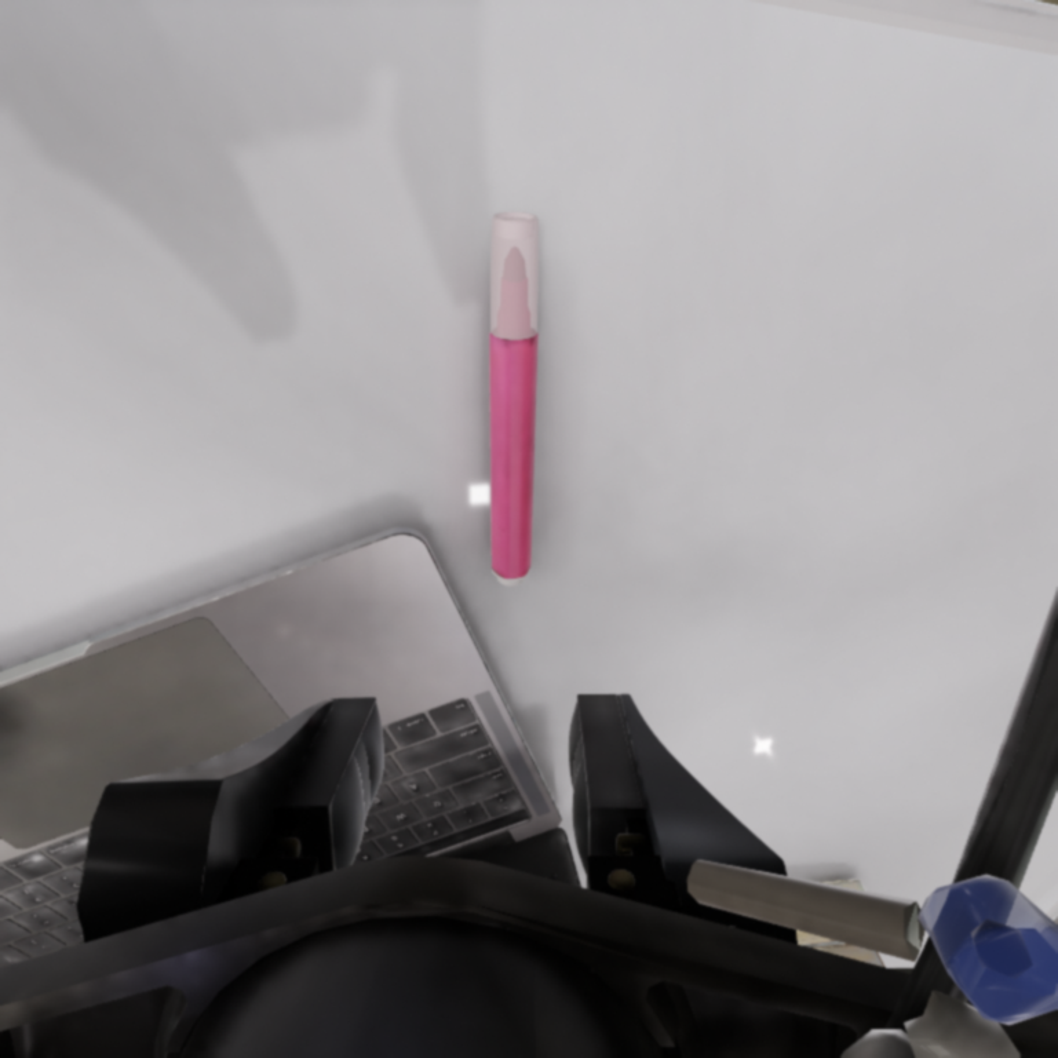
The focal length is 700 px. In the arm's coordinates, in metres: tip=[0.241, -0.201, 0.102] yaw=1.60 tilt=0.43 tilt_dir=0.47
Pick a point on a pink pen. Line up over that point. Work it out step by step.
Pink pen: at (513, 365)
Going straight down, the gripper lands at: (438, 500)
Offset right in the picture: about 0.026 m
Offset up in the picture: about 0.054 m
Picture right, in the arm's axes = (cos(yaw), sin(yaw)) = (cos(1.60), sin(1.60)) = (-0.029, 1.000)
Picture up, in the arm's axes = (-sin(yaw), cos(yaw)) = (-1.000, -0.029)
Move = offset right * picture right + offset up * picture up = 0.026 * (-0.029, 1.000) + 0.054 * (-1.000, -0.029) = (-0.055, 0.024) m
New position = tip + move = (0.241, -0.201) + (-0.055, 0.024) = (0.186, -0.177) m
Distance to move = sqrt((-0.055)^2 + 0.024^2) = 0.060 m
Lined up already (within 0.02 m)? 0.060 >= 0.02, so no
